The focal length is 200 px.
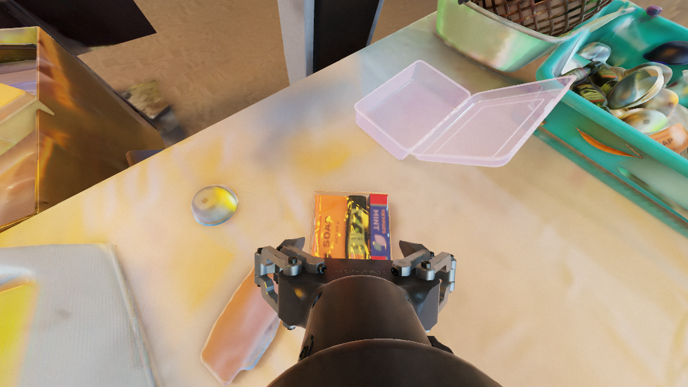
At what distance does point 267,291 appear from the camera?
0.136 meters

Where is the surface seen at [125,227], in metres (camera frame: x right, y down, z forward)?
(-0.266, 0.041, 0.244)

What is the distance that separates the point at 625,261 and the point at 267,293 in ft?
1.432

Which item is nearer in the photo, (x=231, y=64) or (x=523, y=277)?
(x=523, y=277)

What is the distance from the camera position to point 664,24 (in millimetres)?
340

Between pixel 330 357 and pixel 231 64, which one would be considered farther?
pixel 231 64

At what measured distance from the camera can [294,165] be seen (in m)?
0.287

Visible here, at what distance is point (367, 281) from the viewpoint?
0.084m

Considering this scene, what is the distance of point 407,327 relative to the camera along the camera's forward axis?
2.40 inches

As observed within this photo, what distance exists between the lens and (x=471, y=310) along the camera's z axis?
0.751ft

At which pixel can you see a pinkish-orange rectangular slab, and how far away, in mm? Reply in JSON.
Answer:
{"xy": [252, 313], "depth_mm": 201}

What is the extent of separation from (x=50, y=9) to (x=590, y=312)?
152.8cm

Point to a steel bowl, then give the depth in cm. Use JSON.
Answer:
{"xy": [203, 203], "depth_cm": 23.9}

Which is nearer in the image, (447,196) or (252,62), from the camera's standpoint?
(447,196)

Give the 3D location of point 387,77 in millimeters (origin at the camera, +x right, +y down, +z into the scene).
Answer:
(79, -212, 365)

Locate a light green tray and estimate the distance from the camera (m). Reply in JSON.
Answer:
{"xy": [498, 52], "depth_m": 0.357}

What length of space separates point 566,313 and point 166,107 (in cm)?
170.5

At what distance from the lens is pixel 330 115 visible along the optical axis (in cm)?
32.5

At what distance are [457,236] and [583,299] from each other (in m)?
0.158

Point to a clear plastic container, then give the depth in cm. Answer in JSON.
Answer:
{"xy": [419, 125], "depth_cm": 32.6}

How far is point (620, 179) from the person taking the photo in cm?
30.8
